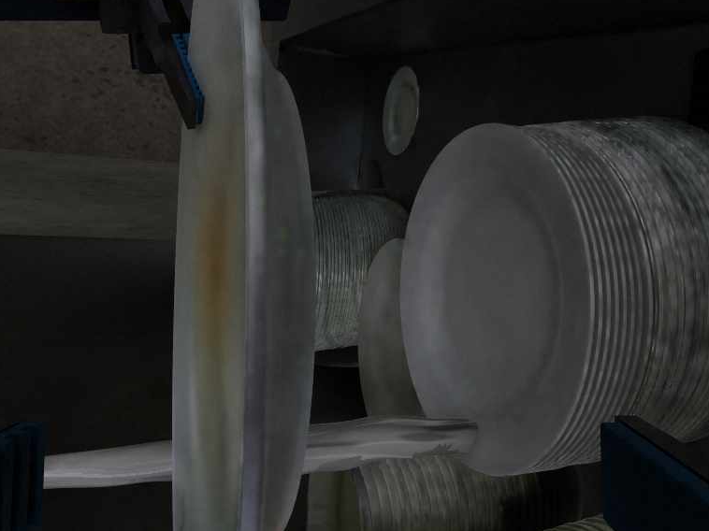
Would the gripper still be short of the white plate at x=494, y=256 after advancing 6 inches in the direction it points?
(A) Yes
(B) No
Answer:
(A)
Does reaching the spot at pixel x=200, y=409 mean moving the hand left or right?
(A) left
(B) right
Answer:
(A)
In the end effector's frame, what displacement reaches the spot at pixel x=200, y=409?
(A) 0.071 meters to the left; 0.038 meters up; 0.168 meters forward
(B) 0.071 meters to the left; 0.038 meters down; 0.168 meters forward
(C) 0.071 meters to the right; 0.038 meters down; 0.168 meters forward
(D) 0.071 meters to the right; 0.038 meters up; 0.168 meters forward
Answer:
(B)
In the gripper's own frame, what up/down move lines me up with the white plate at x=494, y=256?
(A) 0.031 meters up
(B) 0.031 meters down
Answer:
(A)
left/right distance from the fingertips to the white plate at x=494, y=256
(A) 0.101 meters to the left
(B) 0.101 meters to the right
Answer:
(B)
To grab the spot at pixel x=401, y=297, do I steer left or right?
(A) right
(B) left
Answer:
(A)
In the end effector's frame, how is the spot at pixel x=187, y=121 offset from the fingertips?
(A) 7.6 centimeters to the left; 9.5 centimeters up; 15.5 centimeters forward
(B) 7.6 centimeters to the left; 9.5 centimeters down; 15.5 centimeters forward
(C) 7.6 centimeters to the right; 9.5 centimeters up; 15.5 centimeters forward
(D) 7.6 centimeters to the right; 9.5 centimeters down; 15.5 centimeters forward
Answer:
(A)
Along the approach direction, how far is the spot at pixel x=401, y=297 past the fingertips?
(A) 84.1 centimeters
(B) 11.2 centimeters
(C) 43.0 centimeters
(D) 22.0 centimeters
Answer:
(C)
